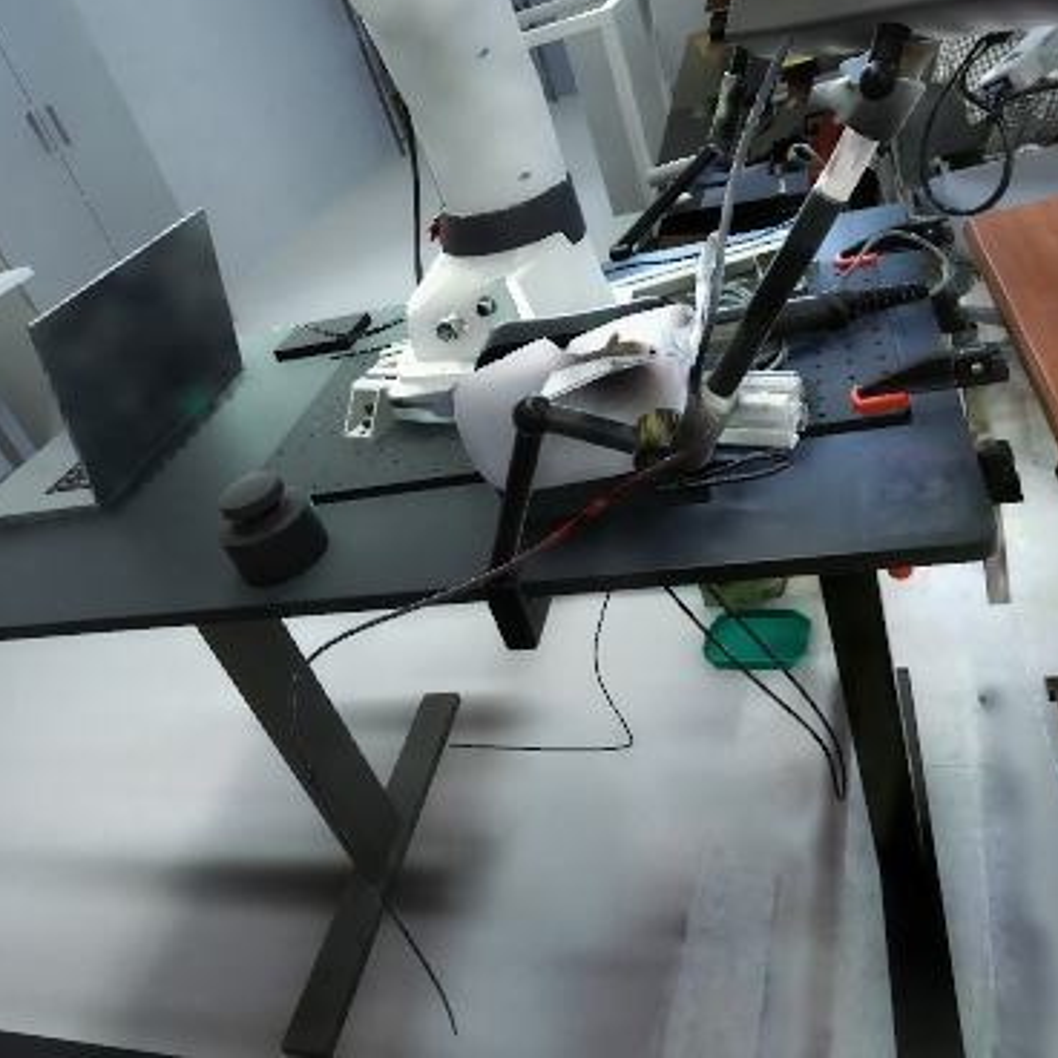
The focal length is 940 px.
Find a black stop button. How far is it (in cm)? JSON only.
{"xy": [265, 521], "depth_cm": 76.2}
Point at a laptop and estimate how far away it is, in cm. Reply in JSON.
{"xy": [148, 363], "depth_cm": 103.5}
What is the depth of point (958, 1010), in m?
1.03
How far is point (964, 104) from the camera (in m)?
1.79
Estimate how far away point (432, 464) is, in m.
0.84
